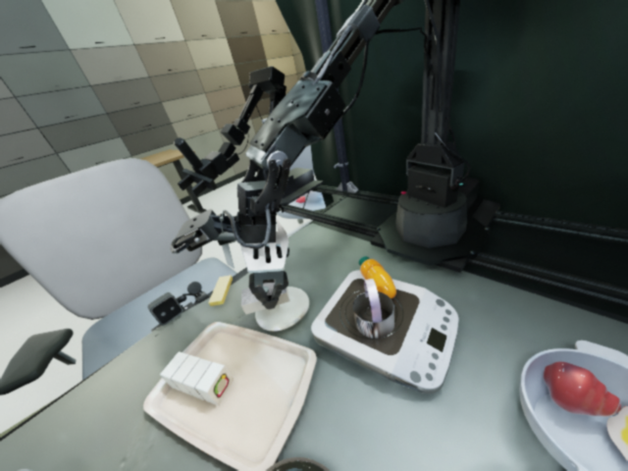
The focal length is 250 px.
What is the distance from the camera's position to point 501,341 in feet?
1.098

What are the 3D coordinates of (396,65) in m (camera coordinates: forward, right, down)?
(0.558, 0.187, -0.383)

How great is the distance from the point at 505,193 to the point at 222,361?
66.2 centimetres

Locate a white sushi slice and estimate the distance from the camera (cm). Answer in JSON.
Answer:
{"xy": [179, 359], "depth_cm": 36.4}

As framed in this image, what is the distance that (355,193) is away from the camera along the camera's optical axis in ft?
2.568

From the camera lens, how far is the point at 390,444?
0.879ft

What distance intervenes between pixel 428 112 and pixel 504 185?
10.91 inches

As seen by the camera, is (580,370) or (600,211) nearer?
(580,370)

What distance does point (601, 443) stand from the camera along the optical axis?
9.30 inches

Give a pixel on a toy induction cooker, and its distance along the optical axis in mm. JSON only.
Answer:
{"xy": [427, 328], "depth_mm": 342}

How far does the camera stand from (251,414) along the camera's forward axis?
12.51 inches

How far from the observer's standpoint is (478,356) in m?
0.325

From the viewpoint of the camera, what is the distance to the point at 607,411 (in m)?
0.231

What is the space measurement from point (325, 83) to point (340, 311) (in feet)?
1.006

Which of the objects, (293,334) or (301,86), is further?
(293,334)

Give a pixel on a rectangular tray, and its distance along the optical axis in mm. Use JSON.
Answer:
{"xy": [281, 377], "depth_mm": 351}

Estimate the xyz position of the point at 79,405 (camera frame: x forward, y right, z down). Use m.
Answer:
(0.378, -0.356, 0.259)

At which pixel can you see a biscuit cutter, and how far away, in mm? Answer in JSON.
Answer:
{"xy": [367, 330], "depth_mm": 331}

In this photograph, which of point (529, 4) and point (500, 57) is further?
point (500, 57)

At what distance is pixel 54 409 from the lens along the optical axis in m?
0.381

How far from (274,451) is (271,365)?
10.8 cm
